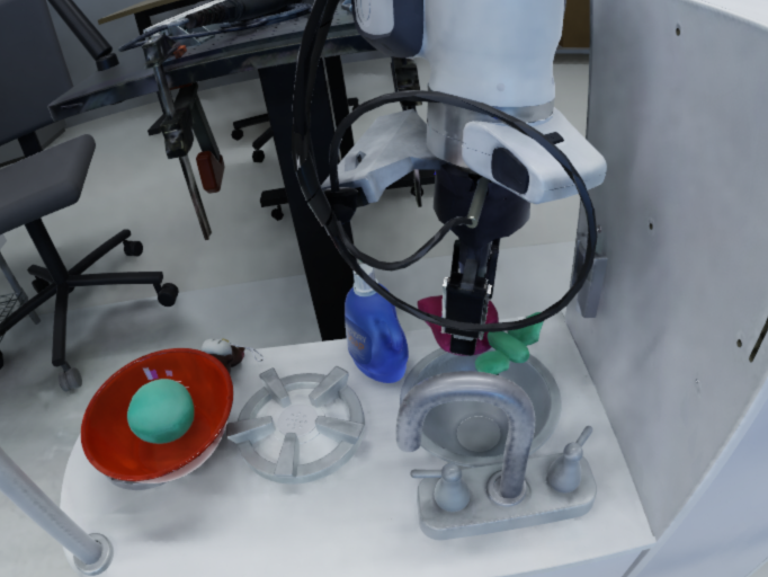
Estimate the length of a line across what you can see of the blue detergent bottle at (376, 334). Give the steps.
Actual size ≈ 6.0 cm
Edges: (347, 338), (404, 331)
Size in the image = √((404 − 347)² + (338 − 331)²) = 57 px
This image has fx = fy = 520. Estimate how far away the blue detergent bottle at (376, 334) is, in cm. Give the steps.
Depth = focal length × actual size ÷ size in the image = 520 × 6.0 ÷ 57 = 54.7 cm
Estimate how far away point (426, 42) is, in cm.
31.1
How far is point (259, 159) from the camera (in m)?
2.099
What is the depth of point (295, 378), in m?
0.555
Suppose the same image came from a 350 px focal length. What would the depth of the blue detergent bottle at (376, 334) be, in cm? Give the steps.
Depth = focal length × actual size ÷ size in the image = 350 × 6.0 ÷ 57 = 36.8 cm
